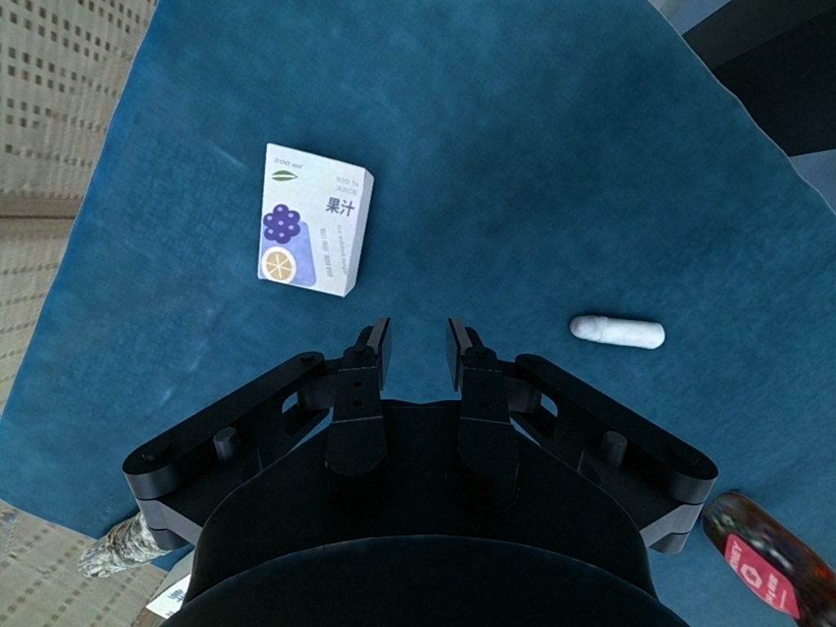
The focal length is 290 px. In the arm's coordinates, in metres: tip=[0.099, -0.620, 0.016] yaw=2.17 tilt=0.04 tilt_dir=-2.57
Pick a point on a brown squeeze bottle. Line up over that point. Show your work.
Brown squeeze bottle: at (766, 540)
Where the gripper would land: (418, 293)
Offset right in the picture ≈ 0.331 m
Offset up in the picture ≈ -0.223 m
Picture right, in the arm's axes = (cos(yaw), sin(yaw)) = (cos(2.17), sin(2.17)) = (-0.564, 0.826)
Picture up, in the arm's axes = (-sin(yaw), cos(yaw)) = (-0.826, -0.564)
Move = offset right × picture right + offset up × picture up = 0.331 × (-0.564, 0.826) + (-0.223) × (-0.826, -0.564) = (-0.002, 0.399) m
Target = tip + move = (0.099, -0.620) + (-0.002, 0.399) = (0.097, -0.221) m
Distance to move = √((-0.002)² + 0.399²) = 0.399 m
Lined up before moving (within 0.02 m)? 0.399 ≥ 0.02, so no
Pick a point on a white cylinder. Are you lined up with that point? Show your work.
White cylinder: at (651, 332)
Where the gripper would land: (418, 293)
Offset right in the picture ≈ 0.196 m
Offset up in the picture ≈ -0.027 m
Picture right, in the arm's axes = (cos(yaw), sin(yaw)) = (cos(2.17), sin(2.17)) = (-0.564, 0.826)
Picture up, in the arm's axes = (-sin(yaw), cos(yaw)) = (-0.826, -0.564)
Move = offset right × picture right + offset up × picture up = 0.196 × (-0.564, 0.826) + (-0.027) × (-0.826, -0.564) = (-0.088, 0.177) m
Target = tip + move = (0.099, -0.620) + (-0.088, 0.177) = (0.011, -0.443) m
Distance to move = √((-0.088)² + 0.177²) = 0.198 m
Lined up (within 0.02 m)? 0.198 ≥ 0.02, so no
